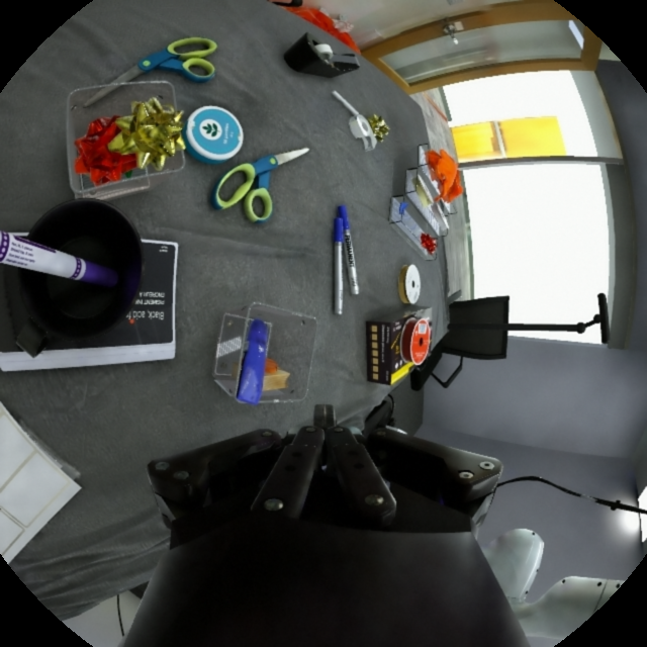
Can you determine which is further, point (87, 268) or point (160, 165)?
point (160, 165)

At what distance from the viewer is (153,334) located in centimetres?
23.4

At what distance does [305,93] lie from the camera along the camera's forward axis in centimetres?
36.8

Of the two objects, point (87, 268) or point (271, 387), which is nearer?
point (87, 268)

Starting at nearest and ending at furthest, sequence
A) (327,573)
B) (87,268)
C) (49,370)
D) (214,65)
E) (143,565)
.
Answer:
(327,573)
(87,268)
(49,370)
(143,565)
(214,65)

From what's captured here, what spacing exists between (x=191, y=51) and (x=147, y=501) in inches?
23.10

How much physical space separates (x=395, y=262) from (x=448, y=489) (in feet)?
2.001

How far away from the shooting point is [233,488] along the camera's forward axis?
0.091 meters

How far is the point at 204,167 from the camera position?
26.8cm

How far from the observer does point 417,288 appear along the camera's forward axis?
0.687 meters

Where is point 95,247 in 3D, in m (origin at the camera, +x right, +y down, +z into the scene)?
(-0.181, -0.061, 0.159)

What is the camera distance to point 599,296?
0.580 m

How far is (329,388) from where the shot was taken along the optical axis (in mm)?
472

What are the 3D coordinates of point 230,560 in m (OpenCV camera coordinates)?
(-0.011, 0.028, 0.022)

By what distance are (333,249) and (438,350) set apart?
155.5 cm

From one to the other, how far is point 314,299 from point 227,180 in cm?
22.2

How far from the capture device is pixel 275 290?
37.2 cm
